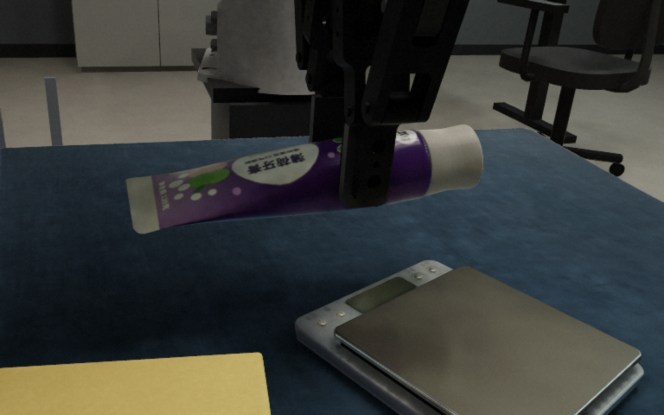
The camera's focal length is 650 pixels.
Give me the range from the camera to the digital scale located at x=405, y=360.
About 26.7 centimeters.
Give me the range from the camera to the point at x=236, y=251.
About 37.6 centimeters.
Give me the range from the camera to the point at x=224, y=151.
About 52.7 centimeters.
Give me the range from the camera to the toothpaste tube located at x=290, y=169.
About 28.3 centimeters.
Give me the range from the camera to the point at x=620, y=305.
About 35.1 centimeters.
Give me the range from the camera to the point at x=214, y=307.
About 32.2 centimeters.
